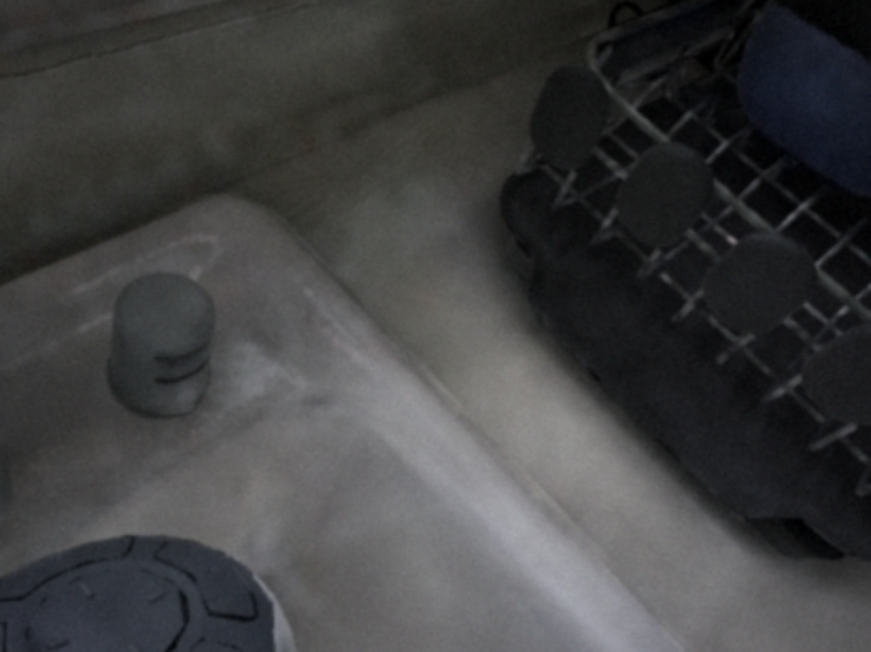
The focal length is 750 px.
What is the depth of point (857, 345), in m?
0.32
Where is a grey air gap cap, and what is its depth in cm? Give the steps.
Location: (162, 334)
Edge pixels: (112, 341), (212, 351)
Size in the image = √((212 - 112)² + (351 - 341)²) = 100 px
Actual size ≈ 3.9 cm
Depth = focal length × actual size / size in the image = 750 × 3.9 / 100 = 29.2 cm
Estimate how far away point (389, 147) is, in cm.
50.0
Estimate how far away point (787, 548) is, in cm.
39.7
